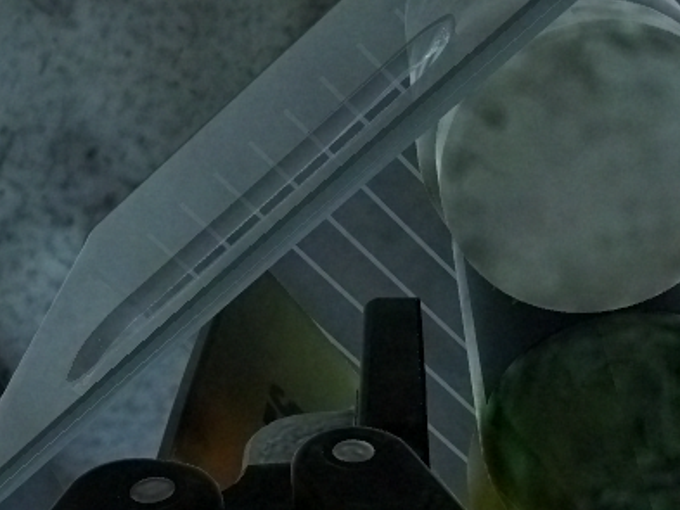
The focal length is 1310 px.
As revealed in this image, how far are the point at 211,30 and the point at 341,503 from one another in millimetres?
192

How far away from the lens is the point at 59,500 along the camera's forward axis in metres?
0.116

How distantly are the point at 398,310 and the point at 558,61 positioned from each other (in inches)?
1.96

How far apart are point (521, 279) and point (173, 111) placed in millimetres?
123

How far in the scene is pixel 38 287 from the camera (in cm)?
31.6

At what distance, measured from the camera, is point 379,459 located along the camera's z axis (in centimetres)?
12.0

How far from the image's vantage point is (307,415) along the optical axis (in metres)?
0.140

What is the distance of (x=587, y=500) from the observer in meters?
0.192

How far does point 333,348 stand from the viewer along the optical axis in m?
0.314

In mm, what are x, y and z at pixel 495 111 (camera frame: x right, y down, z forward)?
(22, -21, 188)

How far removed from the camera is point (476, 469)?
0.307 meters

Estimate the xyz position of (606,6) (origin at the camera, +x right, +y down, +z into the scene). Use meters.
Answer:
(0.039, -0.036, 0.190)

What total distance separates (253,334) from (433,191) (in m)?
0.078

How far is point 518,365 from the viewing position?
0.215 m

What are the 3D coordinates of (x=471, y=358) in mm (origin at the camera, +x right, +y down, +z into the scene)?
(25, 20, 244)

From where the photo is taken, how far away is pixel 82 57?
11.53 inches
